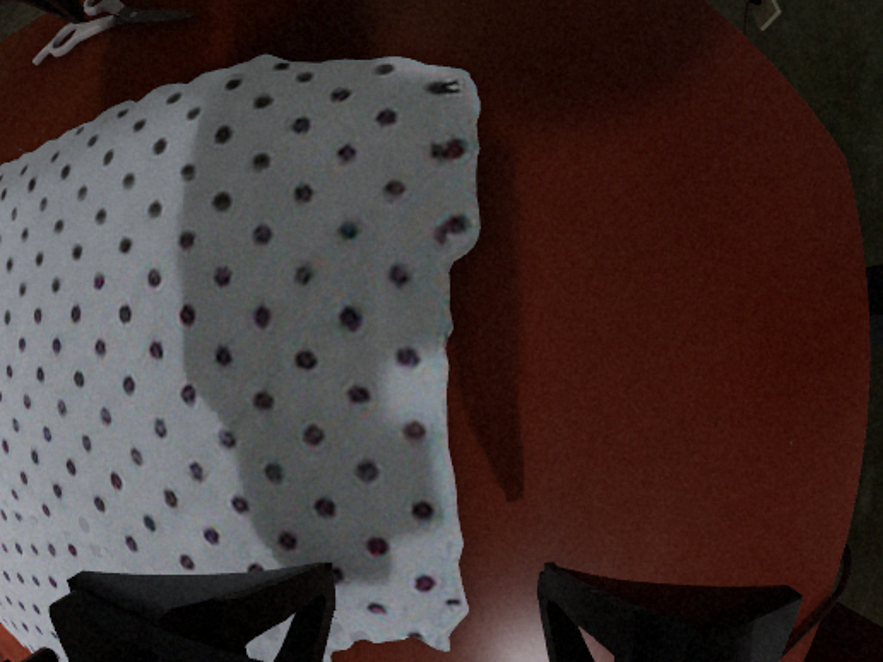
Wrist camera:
Input: How far does the spot at (349, 86) sit from the gripper fingertips (centimeters)? No need to be exact.
Output: 17
Input: Tell me the sideways distance I'd have to cover to line up with the scissors. Give it in centimeters. No need to be exact.
Output: left by 24
Input: What do the fingertips have to move, sideways, up/down and forward/back, to reach the spot at (130, 438) (centimeters)? No need to be exact.
Output: left by 12, up by 3, forward by 1
Input: To center the gripper on the spot at (399, 117), go left or right?
Output: left
Input: From this vantage point, how far off is the scissors (centimeters)? No need to be exact.
Output: 14
Input: Up or down, and how much, to bring the fingers in line with the spot at (399, 117) in the wrist camera picture (centimeters)? No need to be exact.
Output: up by 15
Input: I'm the arm. In my wrist camera, how far is the scissors above or below where I'm pointing (centimeters)? No need to be exact.
Output: up by 24
